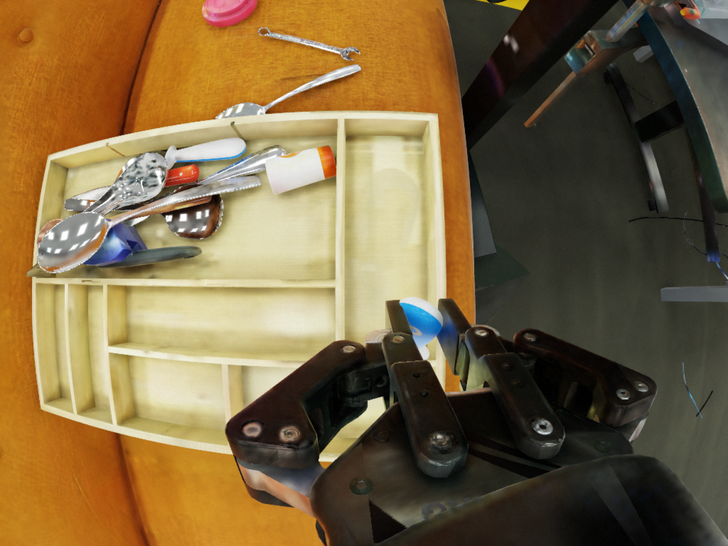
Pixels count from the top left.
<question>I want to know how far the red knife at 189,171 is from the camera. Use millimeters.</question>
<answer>The depth is 293 millimeters.</answer>
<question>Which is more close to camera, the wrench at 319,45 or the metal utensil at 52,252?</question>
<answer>The metal utensil, it seems.</answer>
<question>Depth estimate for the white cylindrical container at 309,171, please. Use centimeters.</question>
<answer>I'd estimate 28.2 centimeters.</answer>
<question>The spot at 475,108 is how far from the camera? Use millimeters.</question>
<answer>It's roughly 617 millimeters from the lens.</answer>
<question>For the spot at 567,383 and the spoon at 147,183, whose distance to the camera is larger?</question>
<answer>The spoon at 147,183, it's more distant.</answer>
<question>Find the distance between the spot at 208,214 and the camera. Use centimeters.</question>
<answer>The spot at 208,214 sits about 30.1 centimeters away.</answer>
